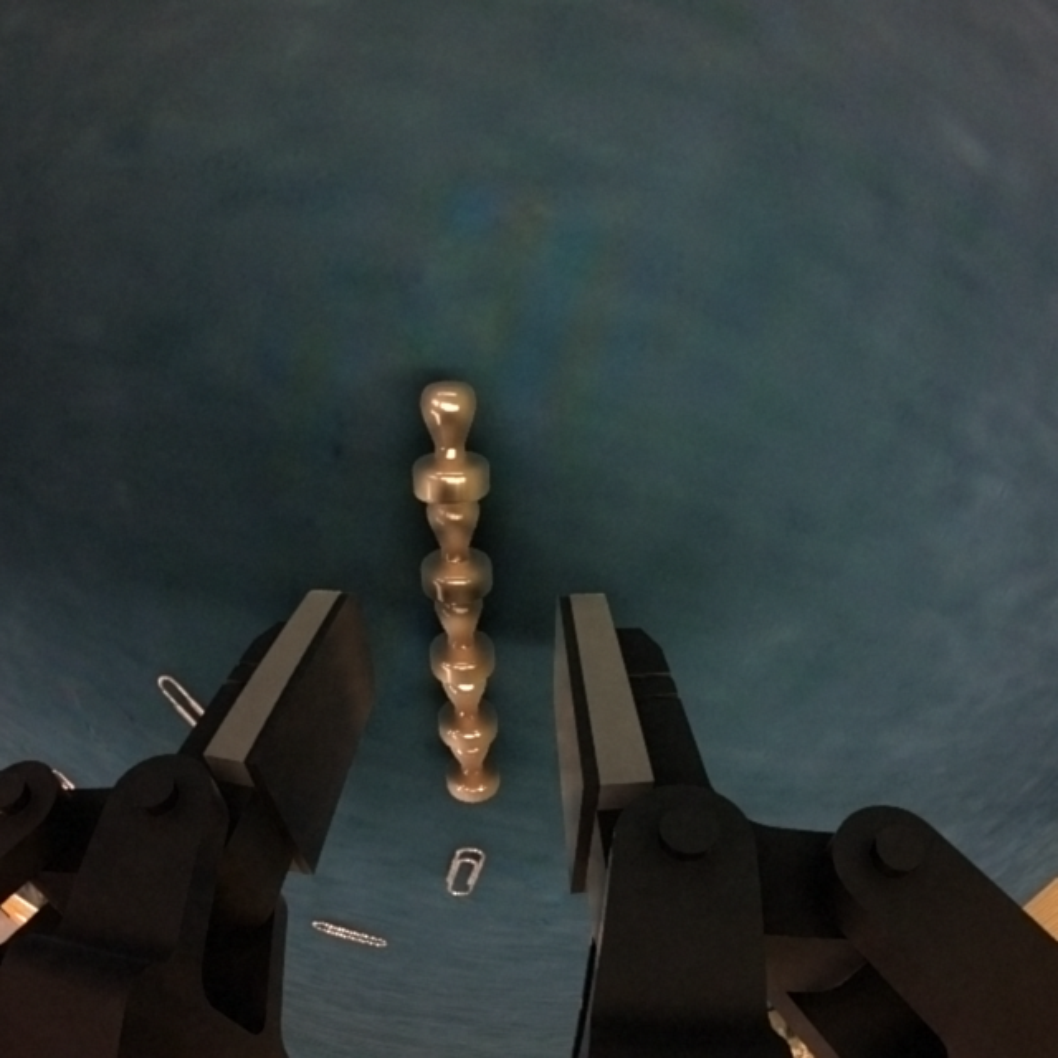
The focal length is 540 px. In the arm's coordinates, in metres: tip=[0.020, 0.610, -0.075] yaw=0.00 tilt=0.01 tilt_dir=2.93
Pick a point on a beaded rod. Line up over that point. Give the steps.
Beaded rod: pixel (453, 500)
Going straight down, the gripper lands at: (460, 635)
Error right in the image ≈ 0.001 m
Error up in the image ≈ 0.025 m
Image right, in the arm's axes = (cos(yaw), sin(yaw)) = (cos(0.00), sin(0.00)) = (1.000, 0.000)
Image up, in the arm's axes = (-sin(yaw), cos(yaw)) = (0.000, 1.000)
Move = error right × image right + error up × image up = 0.001 × (1.000, 0.000) + 0.025 × (0.000, 1.000) = (0.001, 0.025) m
Goal = tip + move = (0.020, 0.610) + (0.001, 0.025) = (0.021, 0.635) m
Distance to move = √(0.001² + 0.025²) = 0.025 m
Lined up already (within 0.02 m)? 0.025 ≥ 0.02, so no
